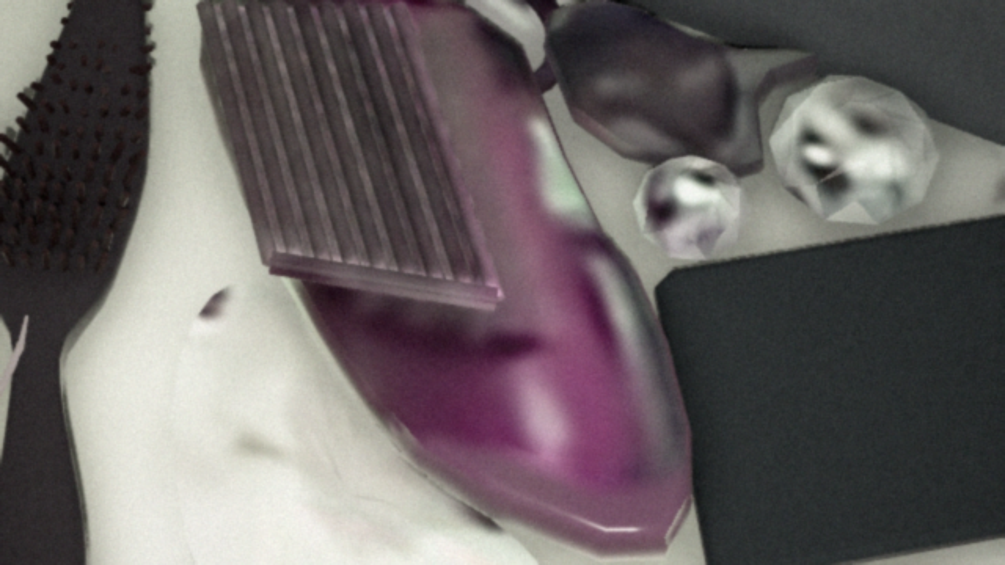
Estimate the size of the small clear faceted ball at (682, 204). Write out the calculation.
Real size ≈ 2.7 cm
Edges: (639, 187), (744, 229)
Size in pixels = √((744 − 639)² + (229 − 187)²) = 113 px
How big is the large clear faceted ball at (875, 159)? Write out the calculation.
Real size ≈ 4.0 cm
Edges: (777, 121), (929, 181)
Size in pixels = √((929 − 777)² + (181 − 121)²) = 163 px
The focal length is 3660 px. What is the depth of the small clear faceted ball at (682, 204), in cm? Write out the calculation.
Depth = focal length × real size / size in pixels = 3660 × 2.7 / 113 = 87.5 cm
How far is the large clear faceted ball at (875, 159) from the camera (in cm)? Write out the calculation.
Depth = focal length × real size / size in pixels = 3660 × 4.0 / 163 = 89.8 cm
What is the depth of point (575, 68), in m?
0.889
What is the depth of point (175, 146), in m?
0.889
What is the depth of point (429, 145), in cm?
87.0
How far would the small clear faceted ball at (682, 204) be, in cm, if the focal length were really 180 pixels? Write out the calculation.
Depth = focal length × real size / size in pixels = 180 × 2.7 / 113 = 4.3 cm
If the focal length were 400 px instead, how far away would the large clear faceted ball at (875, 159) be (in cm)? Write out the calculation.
Depth = focal length × real size / size in pixels = 400 × 4.0 / 163 = 9.8 cm
